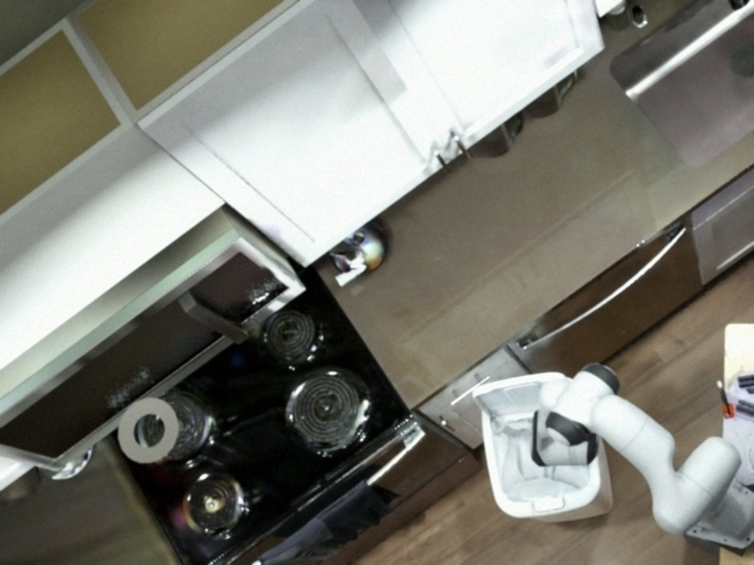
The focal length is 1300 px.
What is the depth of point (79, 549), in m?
3.700
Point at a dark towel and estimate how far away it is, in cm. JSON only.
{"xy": [316, 537], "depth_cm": 364.8}
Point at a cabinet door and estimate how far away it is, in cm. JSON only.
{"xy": [275, 155], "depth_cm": 274.9}
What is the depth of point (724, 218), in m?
3.764
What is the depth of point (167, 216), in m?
2.732
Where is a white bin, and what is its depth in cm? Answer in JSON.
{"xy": [521, 398], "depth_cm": 373.6}
